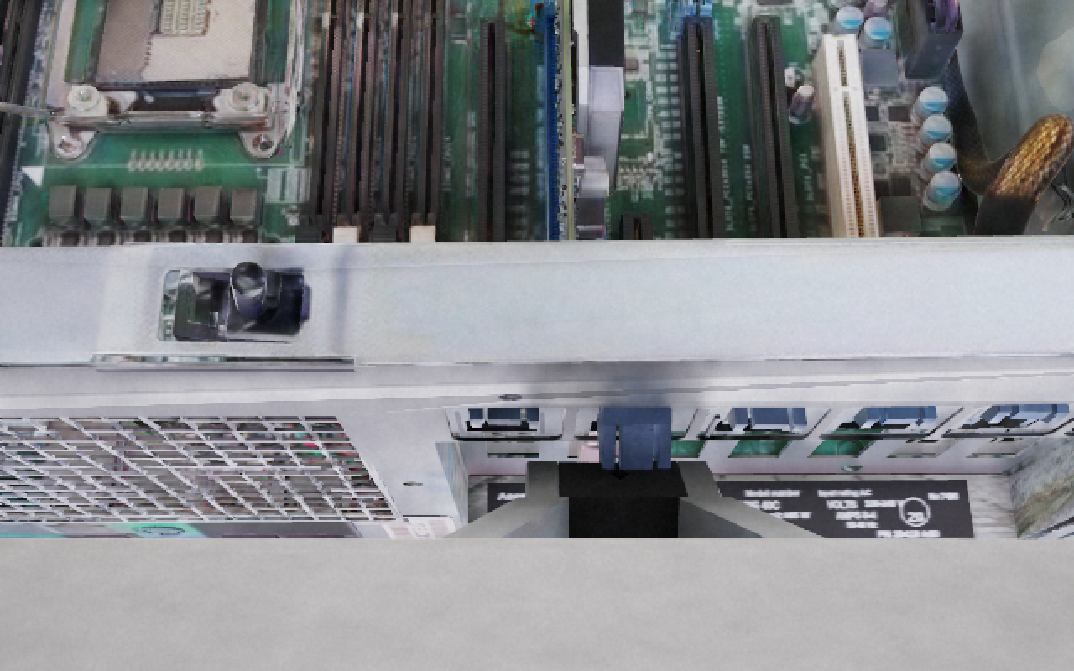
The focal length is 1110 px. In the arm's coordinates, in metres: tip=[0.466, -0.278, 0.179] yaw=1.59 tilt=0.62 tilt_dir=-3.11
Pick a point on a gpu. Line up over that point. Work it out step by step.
Gpu: pixel (581, 98)
Where the gripper would land: (588, 586)
Offset right in the picture ~ -0.003 m
Offset up in the picture ~ 0.101 m
Picture right, in the arm's axes = (cos(yaw), sin(yaw)) = (cos(1.59), sin(1.59)) = (-0.019, 1.000)
Picture up, in the arm's axes = (-sin(yaw), cos(yaw)) = (-1.000, -0.019)
Move = offset right * picture right + offset up * picture up = -0.003 * (-0.019, 1.000) + 0.101 * (-1.000, -0.019) = (-0.101, -0.005) m
New position = tip + move = (0.466, -0.278) + (-0.101, -0.005) = (0.365, -0.283) m
Length of the move = sqrt((-0.101)**2 + (-0.005)**2) = 0.101 m
Lined up before moving (within 0.02 m)? 0.101 >= 0.02, so no
